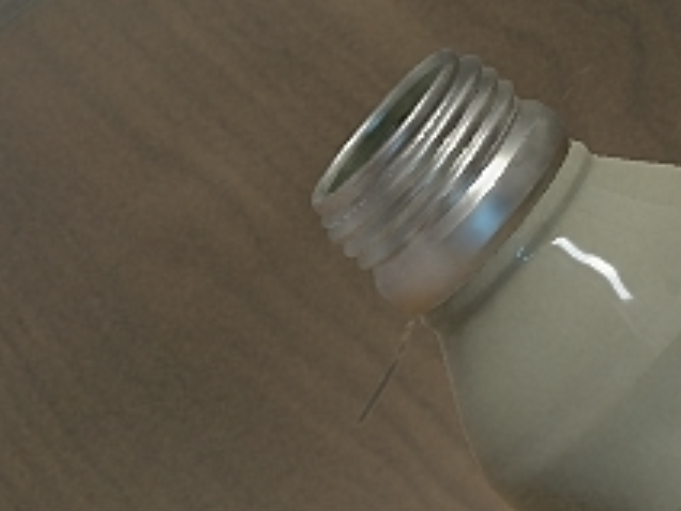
The real-world distance between the spot at [380, 65] and the spot at [110, 261] is approximately 7.9 centimetres.
The real-world distance between the spot at [477, 136] and the spot at [348, 213] is approximately 2.3 centimetres.
The real-world distance between the spot at [470, 335] and the spot at [444, 178] is approximately 2.5 centimetres.
From the lens, the spot at [470, 335] is about 98.3 centimetres away.
From the lens, the spot at [236, 36] is about 161.9 centimetres away.
Looking at the spot at [110, 261] and the spot at [444, 178], the one further back is the spot at [110, 261].
As far as I can tell, the spot at [348, 213] is 98.0 centimetres from the camera.
Measured from the camera, the spot at [380, 65] sits behind the spot at [477, 136] by 56.7 centimetres.
